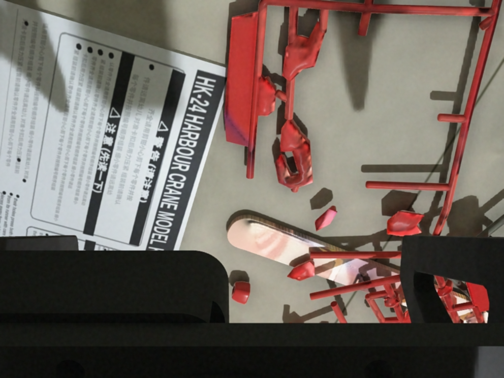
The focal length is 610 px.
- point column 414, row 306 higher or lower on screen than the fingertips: lower
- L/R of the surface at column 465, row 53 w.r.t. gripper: right
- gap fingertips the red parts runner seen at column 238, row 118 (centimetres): 5.1
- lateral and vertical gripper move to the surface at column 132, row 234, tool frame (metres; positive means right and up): -0.043, -0.012
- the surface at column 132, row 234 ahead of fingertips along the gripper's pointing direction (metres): 0.049
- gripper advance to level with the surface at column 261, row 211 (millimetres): 50
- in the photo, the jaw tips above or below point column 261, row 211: below
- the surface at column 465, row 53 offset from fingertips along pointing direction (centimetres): 3.6
